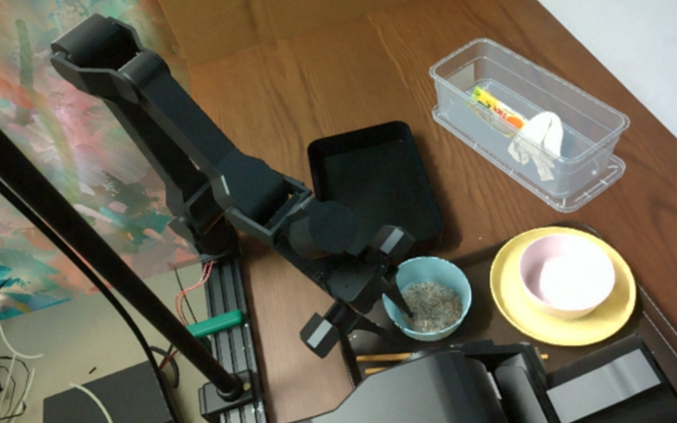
Prompt: What's the straight distance from the point at [45, 171] over to the clear plastic bin @ [487, 57], in mm?
Response: 1163 mm.

Prompt: depth from camera for the pale pink bowl @ [576, 285]
(in mm)
Response: 771 mm.

Prompt: What depth would a depth sensor at the camera report for the clear lid @ [579, 195], in mm?
Response: 867 mm.

